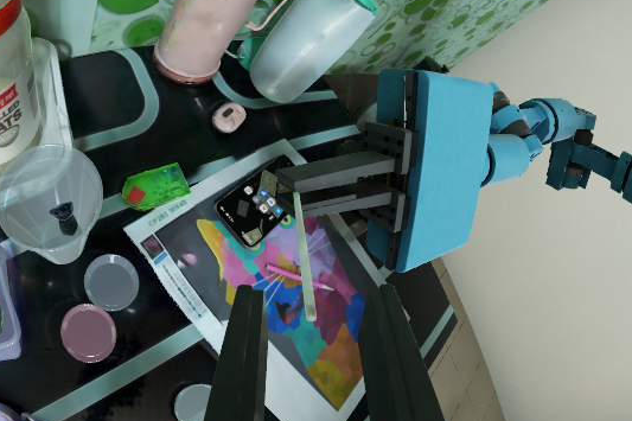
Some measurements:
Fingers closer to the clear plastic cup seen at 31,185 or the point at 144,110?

The clear plastic cup seen at 31,185

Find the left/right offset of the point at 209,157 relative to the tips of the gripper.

12.4 cm left

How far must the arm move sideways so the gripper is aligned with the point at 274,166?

3.3 cm left

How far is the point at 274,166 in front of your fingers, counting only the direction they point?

~39.5 cm

